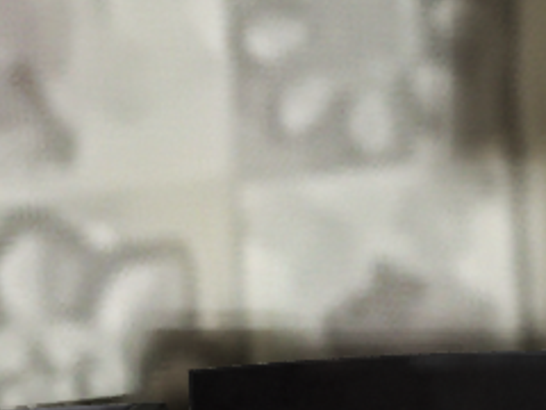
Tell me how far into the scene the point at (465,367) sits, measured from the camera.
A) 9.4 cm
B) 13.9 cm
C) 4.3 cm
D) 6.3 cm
B
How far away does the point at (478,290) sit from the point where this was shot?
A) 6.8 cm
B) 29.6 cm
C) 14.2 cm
C
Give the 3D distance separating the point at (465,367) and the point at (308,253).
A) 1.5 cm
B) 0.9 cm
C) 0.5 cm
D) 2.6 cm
D
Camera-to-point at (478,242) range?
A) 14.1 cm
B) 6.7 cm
A
